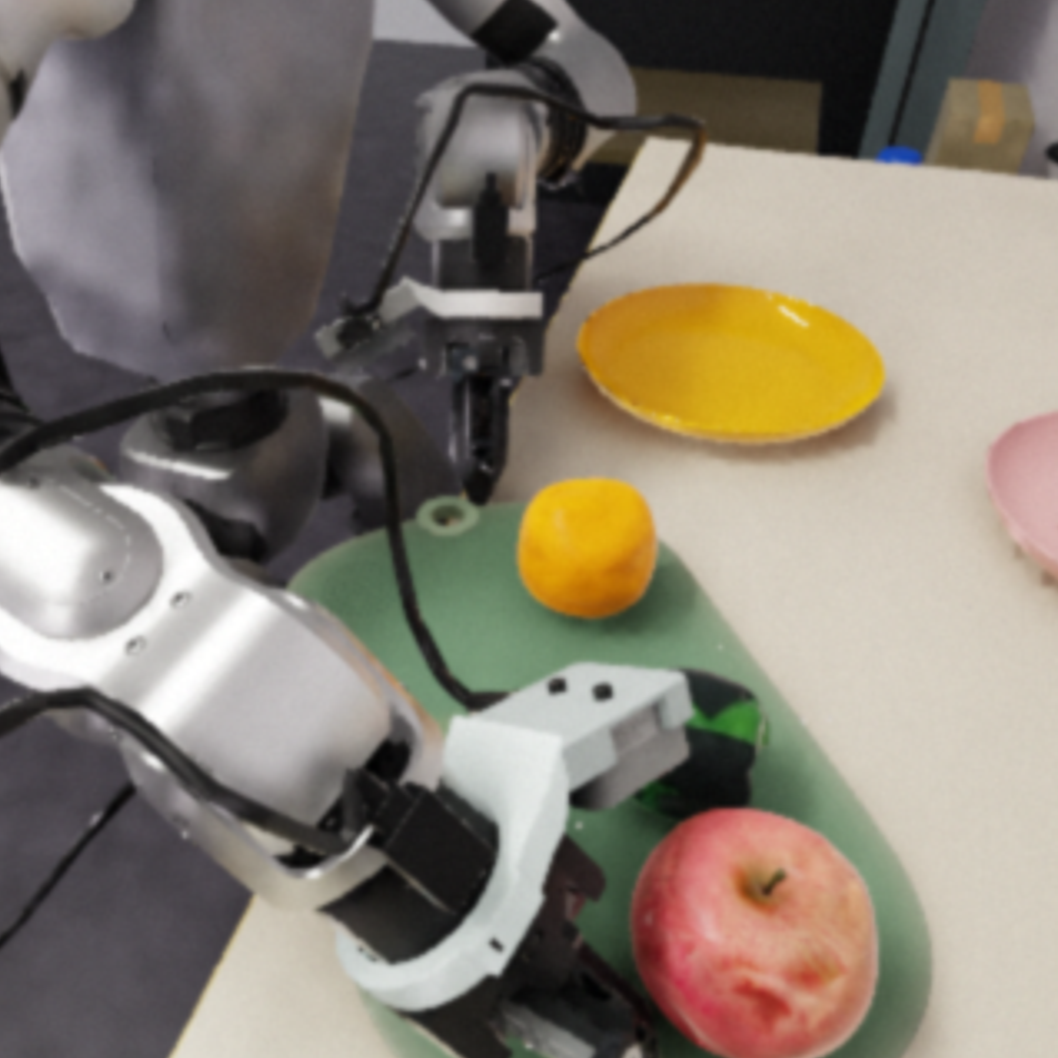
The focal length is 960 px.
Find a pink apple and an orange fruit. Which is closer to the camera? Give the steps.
Pink apple: at (713, 926), depth ≈ 27.2 cm
Orange fruit: at (610, 537), depth ≈ 41.8 cm
Depths: 27.2 < 41.8
Closer to the camera: pink apple
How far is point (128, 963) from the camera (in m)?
1.163
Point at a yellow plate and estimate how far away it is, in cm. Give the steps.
Position in the image: (826, 370)
Opposite edges: (582, 362), (880, 362)
Span in pixels = 880 - 582 = 298 px
Physical span ≈ 19.1 cm
Depth = focal length * physical span / span in pixels = 960 * 19.1 / 298 = 61.5 cm
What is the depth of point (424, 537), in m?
0.500
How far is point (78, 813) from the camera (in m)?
1.322
